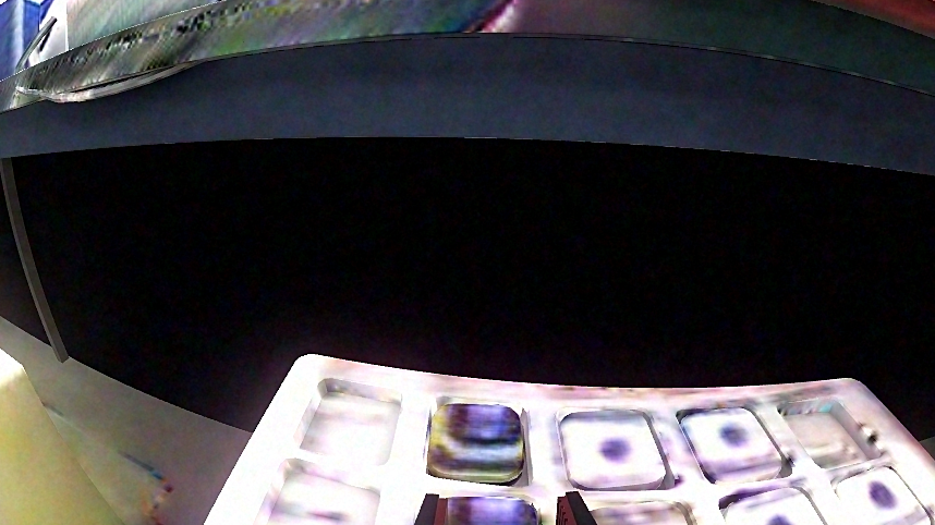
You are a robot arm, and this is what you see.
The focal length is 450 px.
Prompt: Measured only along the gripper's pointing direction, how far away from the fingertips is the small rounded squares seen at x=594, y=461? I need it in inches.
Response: Roughly 1.6 inches.

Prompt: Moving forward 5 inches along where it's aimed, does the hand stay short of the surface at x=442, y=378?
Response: No.

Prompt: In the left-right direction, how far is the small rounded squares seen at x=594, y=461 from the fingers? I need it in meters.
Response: 0.042 meters right.

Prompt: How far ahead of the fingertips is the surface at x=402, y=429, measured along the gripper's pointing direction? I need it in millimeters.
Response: Roughly 57 millimeters.

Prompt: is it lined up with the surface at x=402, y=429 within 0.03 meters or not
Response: No.

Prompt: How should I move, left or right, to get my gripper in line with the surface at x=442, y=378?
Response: Left.

